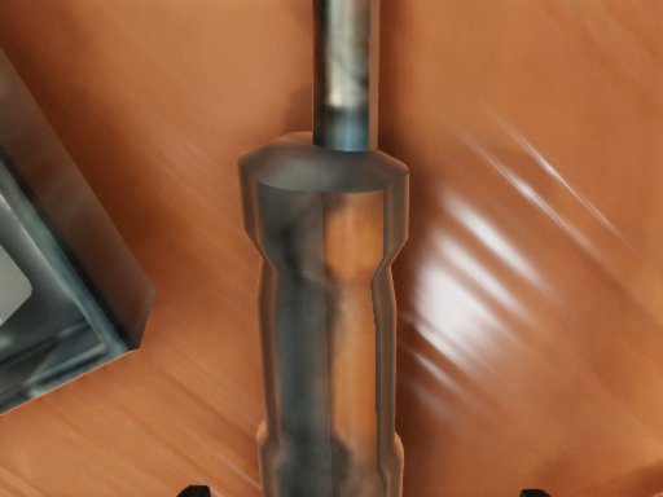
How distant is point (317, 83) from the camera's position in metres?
0.09

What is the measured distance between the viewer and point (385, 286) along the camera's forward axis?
0.309 ft

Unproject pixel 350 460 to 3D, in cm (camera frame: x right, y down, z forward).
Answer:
(0.2, 2.6, 9.8)

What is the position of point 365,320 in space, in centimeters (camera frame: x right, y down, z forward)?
(0.4, 0.8, 9.1)

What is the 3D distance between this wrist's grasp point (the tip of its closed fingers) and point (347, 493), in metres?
0.01

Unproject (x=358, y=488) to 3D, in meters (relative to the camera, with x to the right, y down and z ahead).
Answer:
(0.003, 0.030, 0.099)

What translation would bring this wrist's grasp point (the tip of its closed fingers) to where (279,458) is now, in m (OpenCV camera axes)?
(-0.011, -0.010, -0.005)

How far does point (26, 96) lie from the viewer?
0.298 feet

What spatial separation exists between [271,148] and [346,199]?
13mm

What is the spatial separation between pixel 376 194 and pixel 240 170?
1.7 cm

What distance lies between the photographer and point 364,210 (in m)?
0.08

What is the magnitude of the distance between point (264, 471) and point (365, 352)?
0.088 feet

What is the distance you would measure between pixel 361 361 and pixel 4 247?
0.149ft

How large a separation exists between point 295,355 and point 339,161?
2.4 centimetres

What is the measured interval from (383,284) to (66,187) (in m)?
0.04

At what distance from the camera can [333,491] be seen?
0.10m

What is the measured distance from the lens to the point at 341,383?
94 mm

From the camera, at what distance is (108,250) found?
0.307ft

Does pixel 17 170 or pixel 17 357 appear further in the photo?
pixel 17 357

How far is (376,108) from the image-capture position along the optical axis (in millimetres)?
89

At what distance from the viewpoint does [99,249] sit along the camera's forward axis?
0.09 meters
